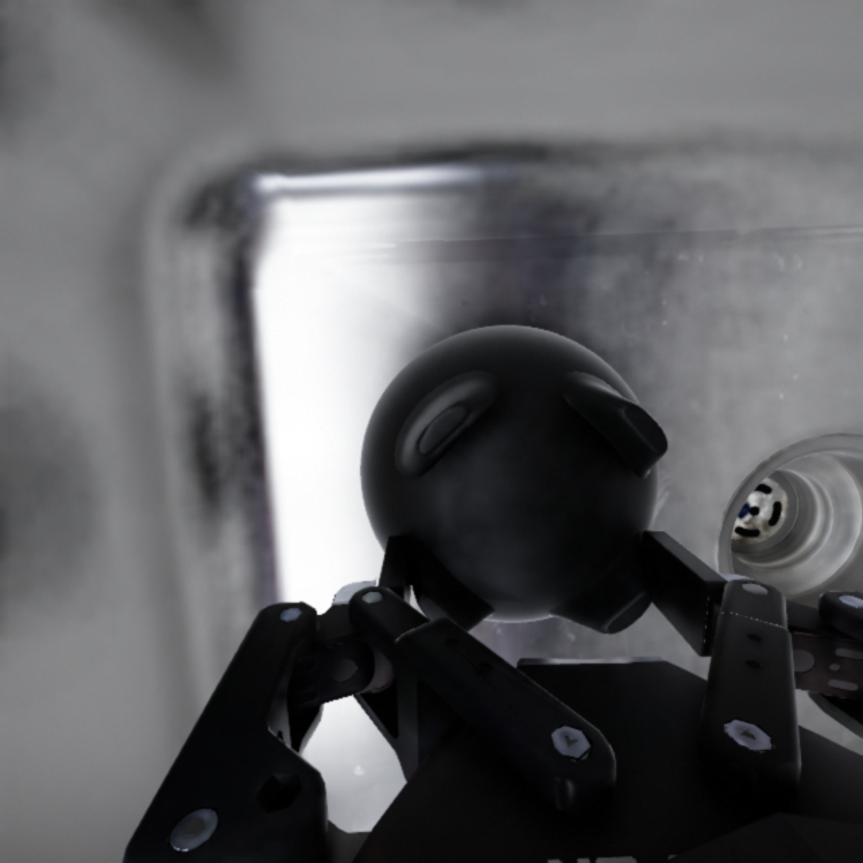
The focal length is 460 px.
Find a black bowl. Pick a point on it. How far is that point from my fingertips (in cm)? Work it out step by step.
Where the fingertips would meet: at (518, 547), depth ≈ 16.7 cm
Black bowl: at (479, 478), depth ≈ 14.1 cm
Forward = object depth − fingertip depth = 14.1 − 16.7 = -2.6 cm
Right of the fingertips ≈ -1.7 cm
Down from the fingertips ≈ -2.8 cm
Distance = √(forward² + right² + down²) = √((-2.6)² + (-1.7)² + (-2.8)²) = 4.2 cm
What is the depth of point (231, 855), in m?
0.055
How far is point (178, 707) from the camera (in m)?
0.173
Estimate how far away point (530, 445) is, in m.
0.140
